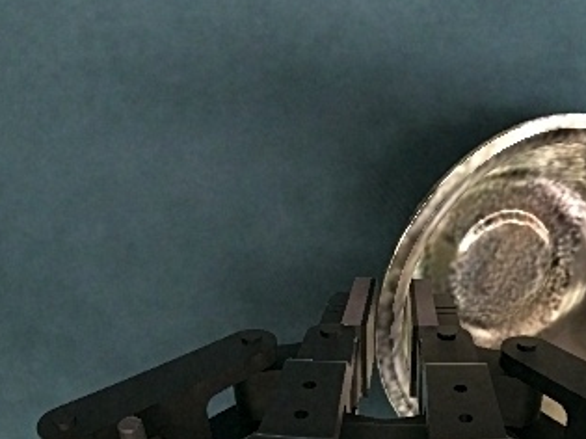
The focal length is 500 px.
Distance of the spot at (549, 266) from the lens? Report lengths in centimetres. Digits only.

18.7

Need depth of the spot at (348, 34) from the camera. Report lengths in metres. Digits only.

0.161

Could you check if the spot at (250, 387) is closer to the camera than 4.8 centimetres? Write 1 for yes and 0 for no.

0

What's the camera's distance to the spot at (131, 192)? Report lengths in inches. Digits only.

6.4

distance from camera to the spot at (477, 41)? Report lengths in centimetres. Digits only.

16.8

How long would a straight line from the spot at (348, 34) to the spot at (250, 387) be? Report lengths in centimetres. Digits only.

11.7

